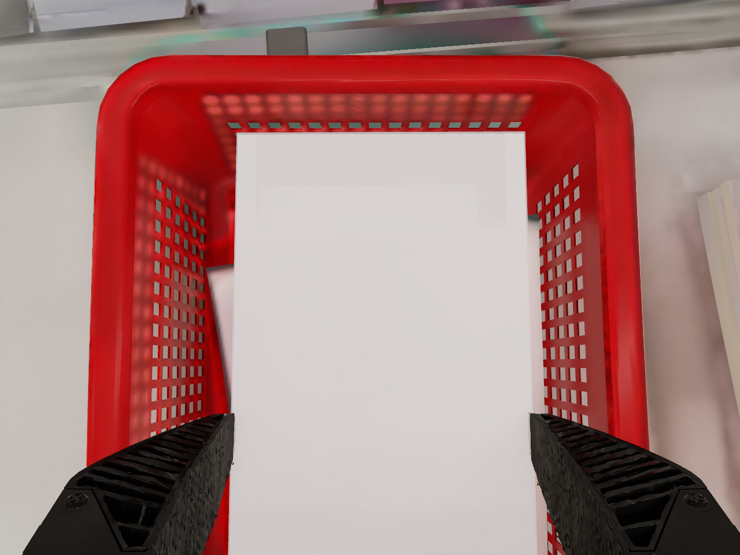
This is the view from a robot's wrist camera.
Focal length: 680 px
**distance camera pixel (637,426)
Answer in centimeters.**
It's about 22.4 centimeters away.

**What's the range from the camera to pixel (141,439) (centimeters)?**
I'd estimate 23.4 centimeters.

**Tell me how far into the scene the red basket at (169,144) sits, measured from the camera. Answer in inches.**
Maybe 10.2 inches.

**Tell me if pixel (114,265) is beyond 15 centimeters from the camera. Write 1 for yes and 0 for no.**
1

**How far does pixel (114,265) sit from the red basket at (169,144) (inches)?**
Just about 2.3 inches.

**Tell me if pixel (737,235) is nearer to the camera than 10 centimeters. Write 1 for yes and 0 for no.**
0

